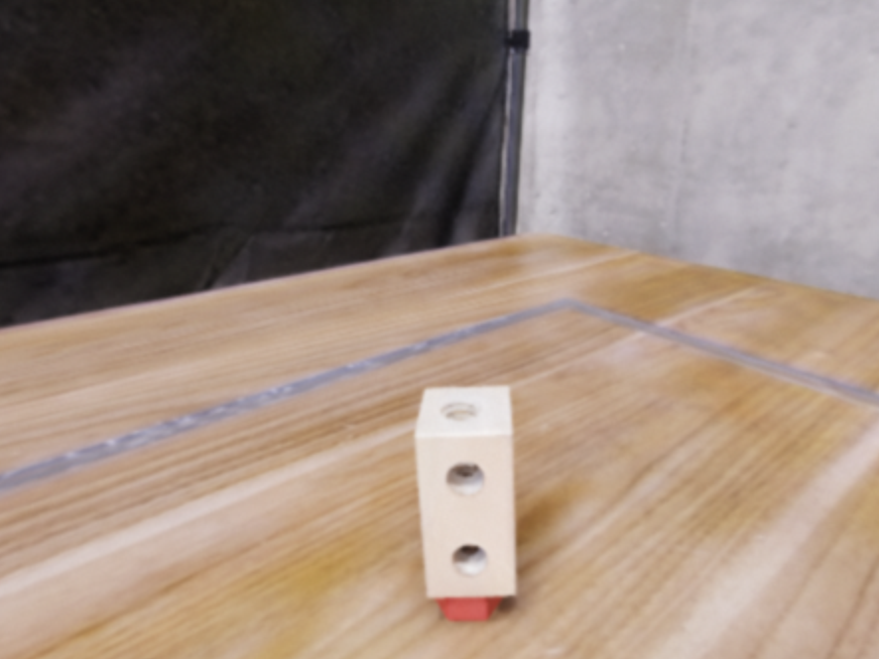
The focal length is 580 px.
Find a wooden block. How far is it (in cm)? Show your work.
Location: (451, 453)
Endpoints: (462, 387), (469, 597)
Apparent size = √((469 - 462)² + (597 - 387)²) = 210 px
True size ≈ 6.7 cm
Distance = focal length · true size / apparent size = 580 · 6.7 / 210 = 18.5 cm
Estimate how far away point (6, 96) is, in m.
0.454
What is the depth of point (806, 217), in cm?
58.6
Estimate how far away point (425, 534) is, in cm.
18.1
